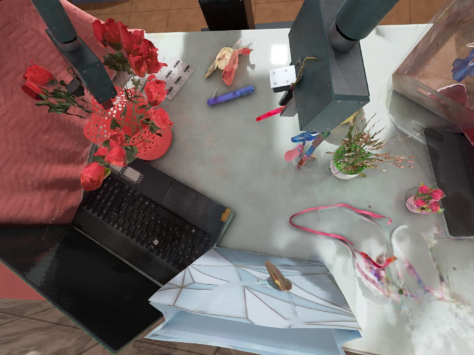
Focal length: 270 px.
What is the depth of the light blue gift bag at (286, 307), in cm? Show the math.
Physical size ≈ 26.3 cm
Edges: (159, 289), (355, 317)
Size in the image = sqrt((355 - 159)^2 + (317 - 289)^2) = 198 px
Depth = focal length * physical size / size in the image = 270 * 26.3 / 198 = 35.9 cm
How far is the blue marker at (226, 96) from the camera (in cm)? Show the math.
Physical size ≈ 9.1 cm
Edges: (207, 103), (239, 93)
Size in the image = sqrt((239 - 207)^2 + (103 - 93)^2) = 34 px
Depth = focal length * physical size / size in the image = 270 * 9.1 / 34 = 72.3 cm
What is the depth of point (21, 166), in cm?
57.8
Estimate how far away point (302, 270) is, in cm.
53.3
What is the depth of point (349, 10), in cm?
24.7
